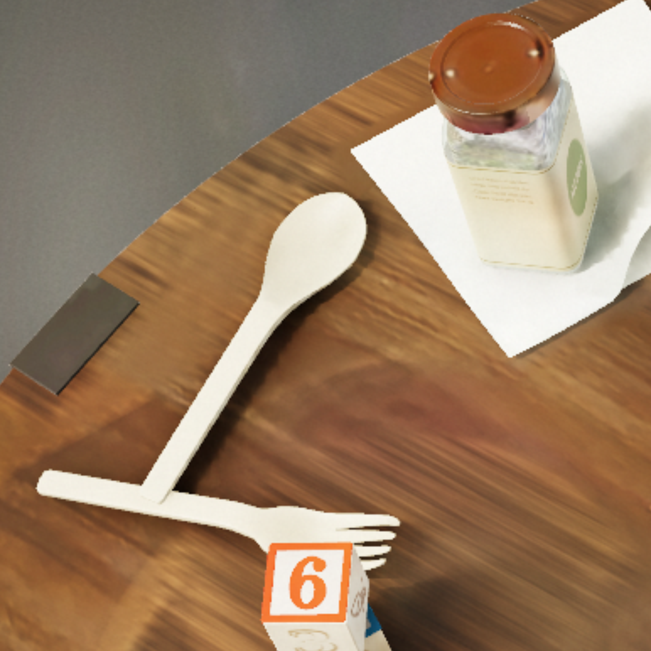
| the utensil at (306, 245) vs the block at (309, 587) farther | The utensil |
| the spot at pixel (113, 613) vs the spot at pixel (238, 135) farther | The spot at pixel (238, 135) |
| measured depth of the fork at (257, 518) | 0.886 meters |
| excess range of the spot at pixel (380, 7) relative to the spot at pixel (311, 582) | 1.108 meters |
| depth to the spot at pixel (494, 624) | 0.851 meters |
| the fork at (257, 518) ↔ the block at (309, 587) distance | 0.083 meters |
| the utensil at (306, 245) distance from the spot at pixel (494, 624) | 0.185 meters |
